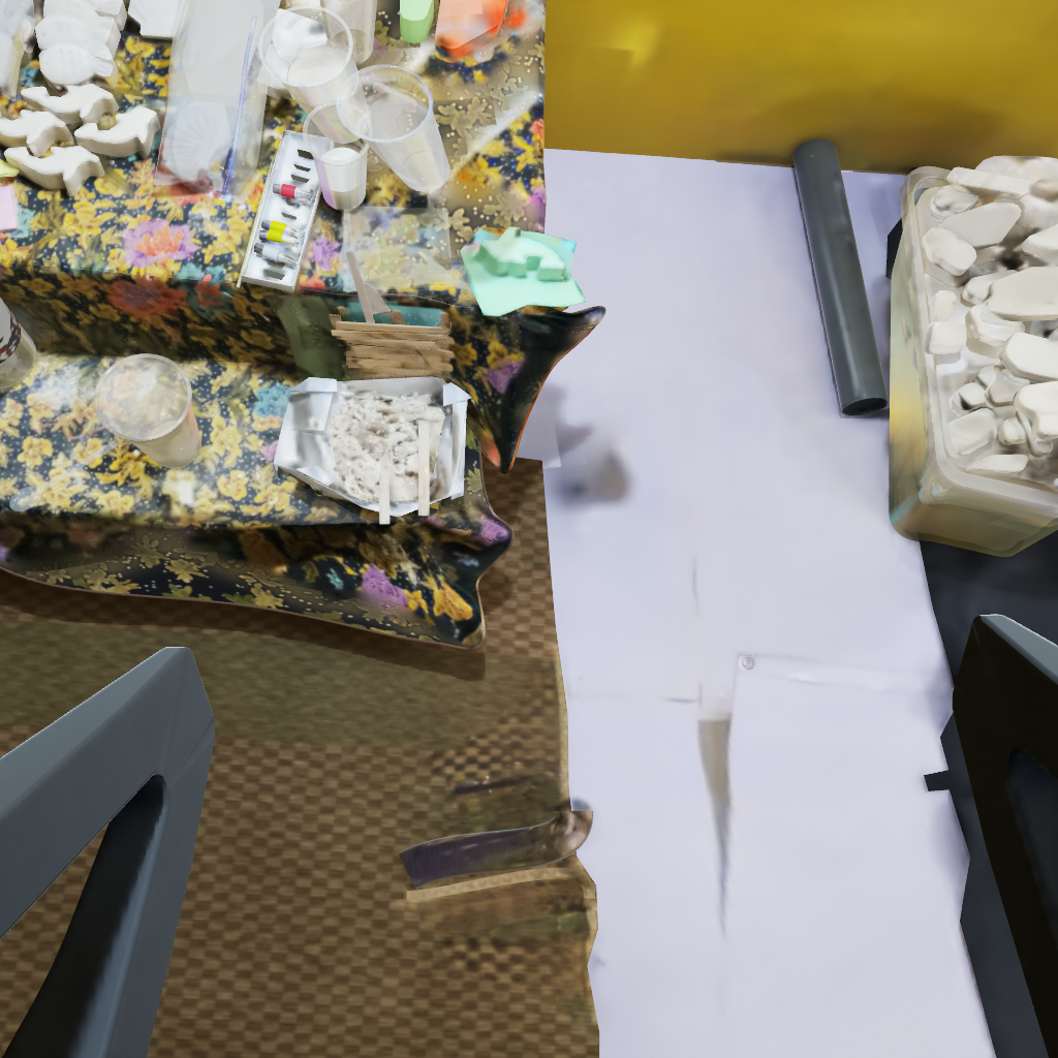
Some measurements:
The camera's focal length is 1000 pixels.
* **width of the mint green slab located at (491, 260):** 0.102 m
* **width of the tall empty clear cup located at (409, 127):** 0.068 m
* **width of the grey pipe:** 0.057 m
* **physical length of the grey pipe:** 0.373 m
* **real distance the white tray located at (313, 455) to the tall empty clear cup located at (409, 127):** 0.323 m
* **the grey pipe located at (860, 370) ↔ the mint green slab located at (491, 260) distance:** 0.538 m
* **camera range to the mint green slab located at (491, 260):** 0.929 m
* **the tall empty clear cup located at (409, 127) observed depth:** 0.927 m
